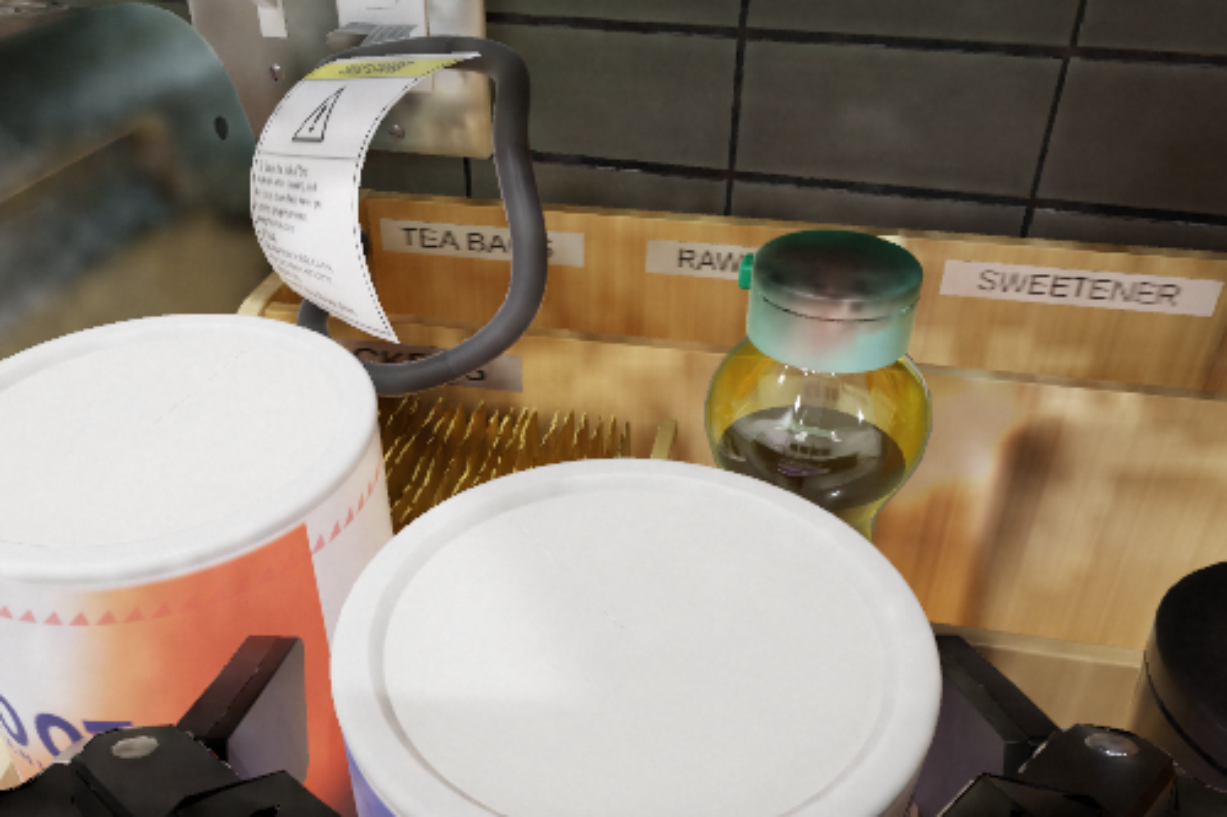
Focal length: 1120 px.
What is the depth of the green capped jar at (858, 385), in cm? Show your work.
Physical size ~ 4.8 cm
Edge pixels: (726, 351), (932, 405)
Apparent size = sqrt((932 - 726)**2 + (405 - 351)**2) = 213 px
Distance = focal length * physical size / apparent size = 1120 * 4.8 / 213 = 25.2 cm
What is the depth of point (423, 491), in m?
0.292
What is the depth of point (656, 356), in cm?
30.6
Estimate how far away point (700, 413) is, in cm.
31.3
